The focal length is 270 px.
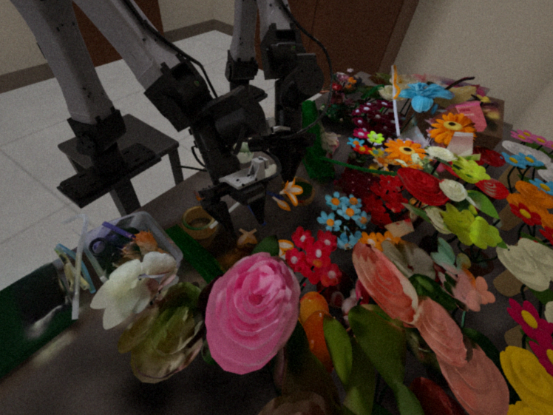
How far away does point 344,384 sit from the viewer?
0.30m

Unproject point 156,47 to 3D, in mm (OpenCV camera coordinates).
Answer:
(-166, -221, 378)

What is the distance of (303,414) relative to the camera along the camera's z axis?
27.4 cm

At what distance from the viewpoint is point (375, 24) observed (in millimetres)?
1608

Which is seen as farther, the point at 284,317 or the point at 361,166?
the point at 361,166

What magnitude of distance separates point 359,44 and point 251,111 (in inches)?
65.47

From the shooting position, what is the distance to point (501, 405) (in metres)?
0.29

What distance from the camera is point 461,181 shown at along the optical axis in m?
0.73

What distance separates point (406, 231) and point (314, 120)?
0.50 metres

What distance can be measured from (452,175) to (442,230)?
38.1cm

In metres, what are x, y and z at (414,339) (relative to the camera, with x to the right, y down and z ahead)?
(0.179, 0.172, 0.356)

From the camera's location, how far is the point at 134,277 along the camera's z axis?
0.38 m

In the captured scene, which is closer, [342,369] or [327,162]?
[342,369]

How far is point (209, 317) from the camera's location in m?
0.30

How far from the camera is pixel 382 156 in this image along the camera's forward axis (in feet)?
2.08

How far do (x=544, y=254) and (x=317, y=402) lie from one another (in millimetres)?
415

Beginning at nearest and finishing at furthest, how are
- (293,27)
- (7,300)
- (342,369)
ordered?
(342,369) < (7,300) < (293,27)
